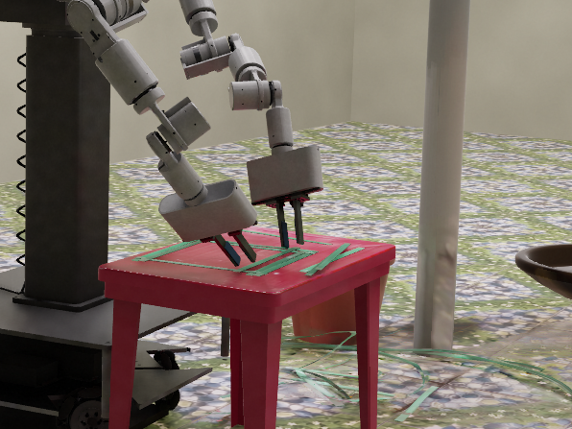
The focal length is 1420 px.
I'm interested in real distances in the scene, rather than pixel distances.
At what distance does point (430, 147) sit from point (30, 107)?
3.881ft

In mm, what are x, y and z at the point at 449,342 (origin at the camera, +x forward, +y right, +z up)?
(3875, 446, -348)

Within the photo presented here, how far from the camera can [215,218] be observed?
260.9 centimetres

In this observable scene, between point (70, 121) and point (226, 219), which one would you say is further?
point (70, 121)

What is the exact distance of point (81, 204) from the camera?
3052 millimetres

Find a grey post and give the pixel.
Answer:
(437, 277)

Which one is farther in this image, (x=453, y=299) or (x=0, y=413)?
(x=453, y=299)

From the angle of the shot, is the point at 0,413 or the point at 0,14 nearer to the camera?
the point at 0,14

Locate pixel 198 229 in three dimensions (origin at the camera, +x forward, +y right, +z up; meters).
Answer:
(2.641, -0.163, -0.028)

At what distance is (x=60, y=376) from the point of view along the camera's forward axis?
3.11 meters

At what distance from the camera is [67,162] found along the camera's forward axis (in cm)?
303.4

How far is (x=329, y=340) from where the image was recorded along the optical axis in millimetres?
3958

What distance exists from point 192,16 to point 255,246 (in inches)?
23.91

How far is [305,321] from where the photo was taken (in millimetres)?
3973

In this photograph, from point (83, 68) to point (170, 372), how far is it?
703mm

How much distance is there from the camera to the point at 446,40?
371.9 centimetres

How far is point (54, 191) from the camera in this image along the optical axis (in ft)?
10.04

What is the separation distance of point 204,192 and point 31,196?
2.098 ft
